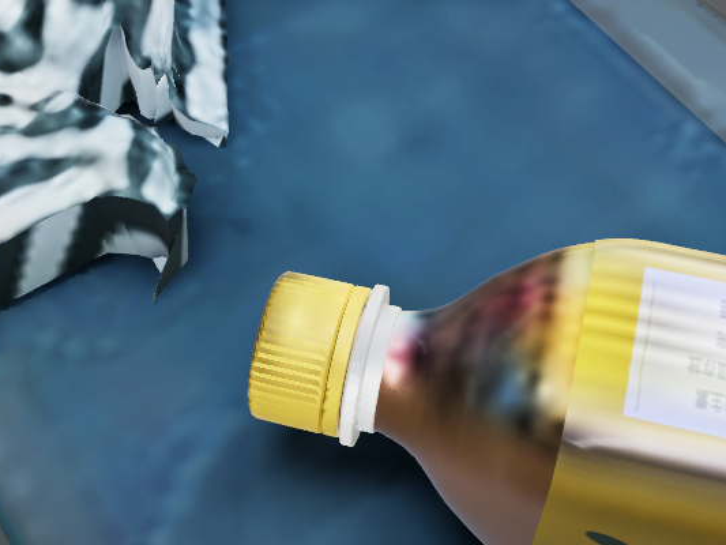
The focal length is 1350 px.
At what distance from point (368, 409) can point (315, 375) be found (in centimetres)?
1.3

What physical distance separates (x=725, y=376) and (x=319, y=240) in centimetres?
11.9

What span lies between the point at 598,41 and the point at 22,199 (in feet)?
0.54

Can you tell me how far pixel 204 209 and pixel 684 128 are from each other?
5.03 inches

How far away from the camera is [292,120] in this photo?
35.3cm

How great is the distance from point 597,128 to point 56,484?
16.5 cm

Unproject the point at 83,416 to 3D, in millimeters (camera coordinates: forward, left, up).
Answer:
(302, 63, -32)

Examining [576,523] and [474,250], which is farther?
[474,250]

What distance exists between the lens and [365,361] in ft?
0.86

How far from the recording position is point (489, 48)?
370 mm

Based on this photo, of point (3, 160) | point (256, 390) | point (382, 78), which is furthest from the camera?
point (382, 78)

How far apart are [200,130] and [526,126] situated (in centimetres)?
8.5

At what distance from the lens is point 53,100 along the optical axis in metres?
0.32

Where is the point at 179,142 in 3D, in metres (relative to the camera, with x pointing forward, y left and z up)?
(0.347, 0.047, 0.034)

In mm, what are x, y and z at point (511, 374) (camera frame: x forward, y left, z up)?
(248, -27, -19)

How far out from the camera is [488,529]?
0.26 metres

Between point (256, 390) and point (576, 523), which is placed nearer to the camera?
point (576, 523)

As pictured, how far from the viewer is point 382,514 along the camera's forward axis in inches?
11.47

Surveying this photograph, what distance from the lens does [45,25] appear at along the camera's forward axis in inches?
13.02

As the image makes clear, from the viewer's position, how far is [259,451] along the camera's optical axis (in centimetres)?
29.9

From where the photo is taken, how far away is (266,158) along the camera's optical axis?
345mm

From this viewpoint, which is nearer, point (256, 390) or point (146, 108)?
point (256, 390)

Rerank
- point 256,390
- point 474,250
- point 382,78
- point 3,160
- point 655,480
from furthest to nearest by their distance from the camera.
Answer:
point 382,78 > point 474,250 > point 3,160 > point 256,390 > point 655,480
